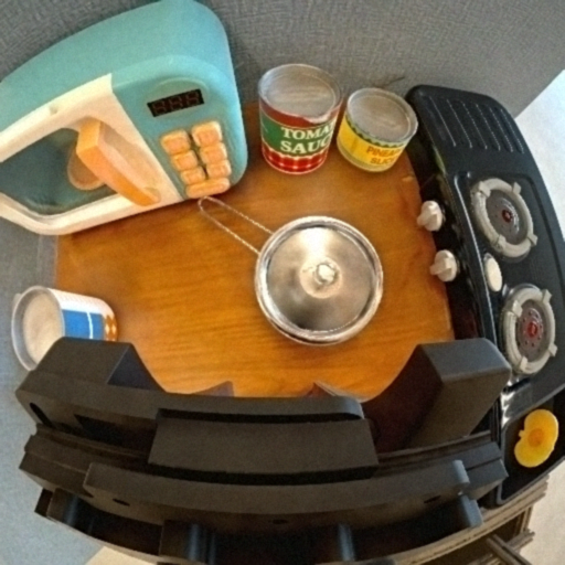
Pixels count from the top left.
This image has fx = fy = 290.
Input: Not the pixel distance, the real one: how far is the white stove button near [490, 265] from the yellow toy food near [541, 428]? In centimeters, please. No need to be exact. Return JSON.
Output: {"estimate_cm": 19}
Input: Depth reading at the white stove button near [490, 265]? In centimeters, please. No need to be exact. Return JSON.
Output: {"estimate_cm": 21}
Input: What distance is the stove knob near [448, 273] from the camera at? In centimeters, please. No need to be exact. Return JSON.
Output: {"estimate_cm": 22}
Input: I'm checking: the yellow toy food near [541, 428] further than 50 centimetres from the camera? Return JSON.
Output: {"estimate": false}
